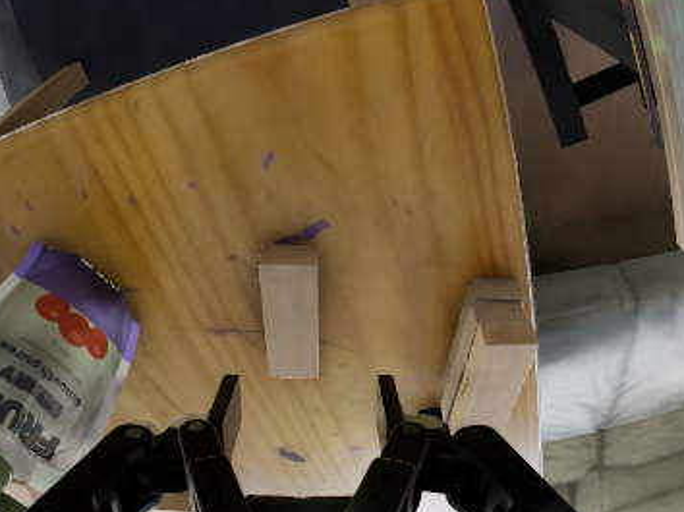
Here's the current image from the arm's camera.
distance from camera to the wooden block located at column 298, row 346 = 10.4 in
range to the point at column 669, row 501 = 50.8 in
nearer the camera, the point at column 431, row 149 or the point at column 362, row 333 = the point at column 431, row 149
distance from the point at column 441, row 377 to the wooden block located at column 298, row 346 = 3.5 in
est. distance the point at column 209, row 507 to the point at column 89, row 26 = 29.7 in
